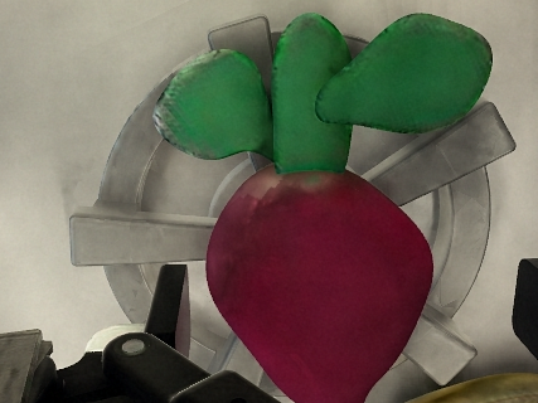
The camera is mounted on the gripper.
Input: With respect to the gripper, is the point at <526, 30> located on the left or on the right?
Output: right
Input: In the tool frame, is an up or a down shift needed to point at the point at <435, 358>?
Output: down
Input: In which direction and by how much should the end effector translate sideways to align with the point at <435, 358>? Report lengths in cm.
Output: 4 right
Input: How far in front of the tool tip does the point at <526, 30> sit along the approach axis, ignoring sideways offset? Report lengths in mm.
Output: 39
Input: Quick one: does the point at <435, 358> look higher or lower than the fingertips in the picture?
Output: lower
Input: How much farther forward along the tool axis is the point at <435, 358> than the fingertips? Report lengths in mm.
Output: 13
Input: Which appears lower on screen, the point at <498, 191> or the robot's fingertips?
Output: the robot's fingertips
